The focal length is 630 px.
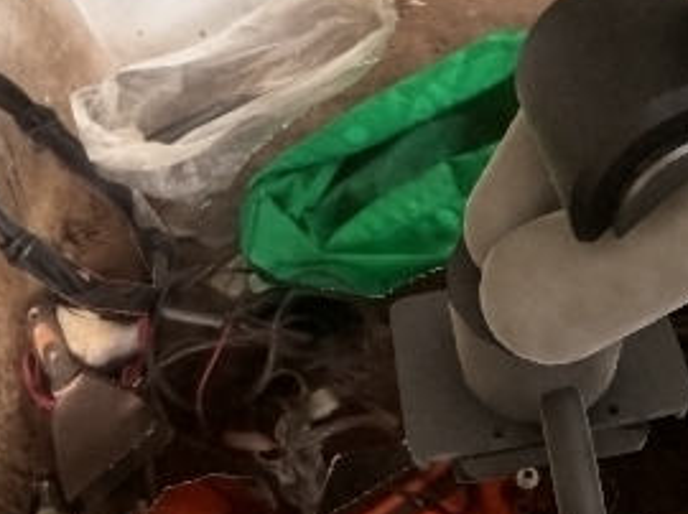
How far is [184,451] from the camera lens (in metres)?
0.435

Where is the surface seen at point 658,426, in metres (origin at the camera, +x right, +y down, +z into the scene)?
(0.165, 0.083, 0.289)

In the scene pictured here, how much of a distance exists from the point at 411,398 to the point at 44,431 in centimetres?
39.9

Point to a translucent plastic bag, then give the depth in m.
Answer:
(151, 105), 0.467 m

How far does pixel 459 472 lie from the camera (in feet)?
0.720

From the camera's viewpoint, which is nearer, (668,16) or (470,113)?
(668,16)

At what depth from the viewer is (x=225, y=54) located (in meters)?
0.557

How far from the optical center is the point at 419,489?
0.328 m

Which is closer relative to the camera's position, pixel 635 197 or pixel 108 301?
pixel 635 197

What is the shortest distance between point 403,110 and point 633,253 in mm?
392

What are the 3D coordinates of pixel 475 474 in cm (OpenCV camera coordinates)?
(4.8, 7.7, 21.2)

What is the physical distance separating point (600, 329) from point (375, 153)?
0.352 metres

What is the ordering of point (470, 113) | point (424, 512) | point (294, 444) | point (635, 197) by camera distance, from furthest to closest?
1. point (470, 113)
2. point (294, 444)
3. point (424, 512)
4. point (635, 197)

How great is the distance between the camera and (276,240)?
0.428 metres

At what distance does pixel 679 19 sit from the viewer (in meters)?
0.111

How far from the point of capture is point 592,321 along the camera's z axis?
0.135 meters

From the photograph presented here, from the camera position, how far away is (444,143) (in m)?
0.466

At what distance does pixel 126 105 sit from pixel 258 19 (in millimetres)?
172
